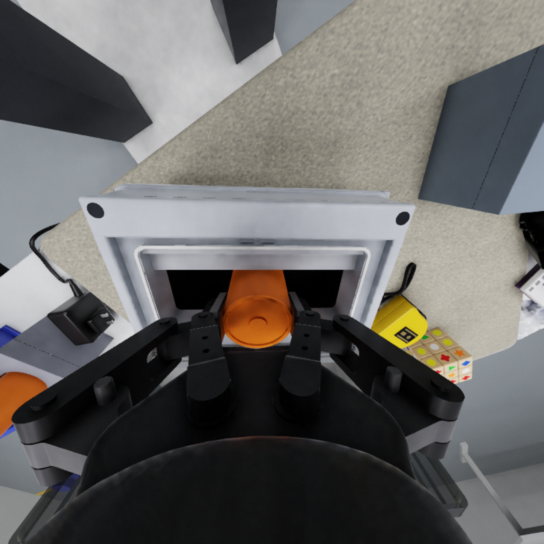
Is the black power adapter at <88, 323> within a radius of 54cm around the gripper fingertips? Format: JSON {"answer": true}
